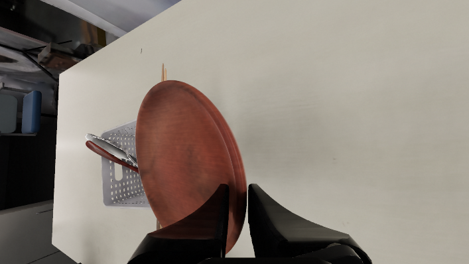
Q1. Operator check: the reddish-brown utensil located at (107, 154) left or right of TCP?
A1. Left.

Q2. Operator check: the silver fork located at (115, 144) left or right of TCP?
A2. Left.

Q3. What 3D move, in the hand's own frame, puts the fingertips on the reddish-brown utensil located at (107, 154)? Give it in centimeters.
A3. 24.5 cm to the left / 3.6 cm down / 21.9 cm forward.

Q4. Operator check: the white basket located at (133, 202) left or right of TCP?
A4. Left.

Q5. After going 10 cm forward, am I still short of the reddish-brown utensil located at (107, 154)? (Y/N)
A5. Y.

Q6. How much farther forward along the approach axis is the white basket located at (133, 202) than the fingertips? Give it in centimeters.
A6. 18.1 cm.

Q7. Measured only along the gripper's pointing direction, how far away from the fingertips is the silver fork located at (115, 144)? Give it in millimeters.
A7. 216 mm.

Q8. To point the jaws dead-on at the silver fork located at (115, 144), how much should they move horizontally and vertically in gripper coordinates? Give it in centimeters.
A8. 22.6 cm to the left / 1.6 cm down.

